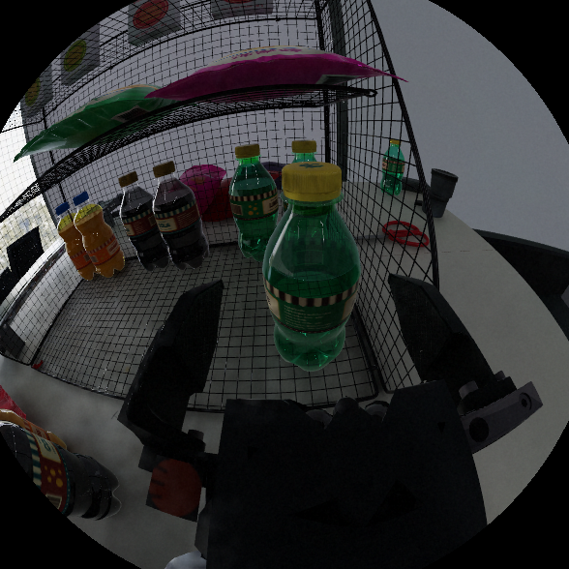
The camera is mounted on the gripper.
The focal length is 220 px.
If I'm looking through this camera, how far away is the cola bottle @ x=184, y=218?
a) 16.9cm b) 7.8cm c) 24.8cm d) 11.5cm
c
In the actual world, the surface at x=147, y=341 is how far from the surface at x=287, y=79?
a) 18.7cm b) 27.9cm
b
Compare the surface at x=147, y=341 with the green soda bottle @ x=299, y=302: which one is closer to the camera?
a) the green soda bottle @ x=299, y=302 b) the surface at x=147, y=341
a
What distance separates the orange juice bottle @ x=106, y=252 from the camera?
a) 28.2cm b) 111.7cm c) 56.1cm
a
